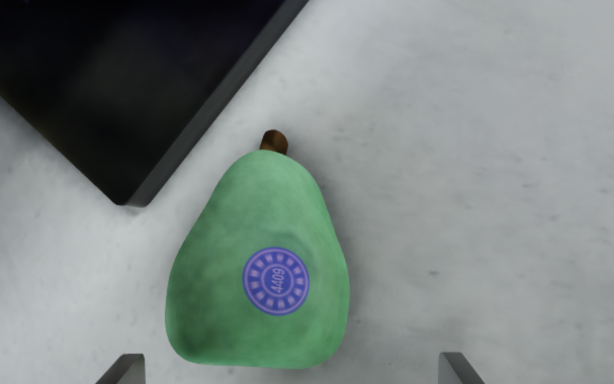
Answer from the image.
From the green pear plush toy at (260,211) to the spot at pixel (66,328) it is 5.0 in.
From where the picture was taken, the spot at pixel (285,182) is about 7.2 in away.
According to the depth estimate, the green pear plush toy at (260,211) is 6.7 in from the camera.
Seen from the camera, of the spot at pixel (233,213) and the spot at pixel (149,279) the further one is the spot at pixel (149,279).
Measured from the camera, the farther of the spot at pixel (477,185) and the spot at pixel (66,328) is the spot at pixel (66,328).
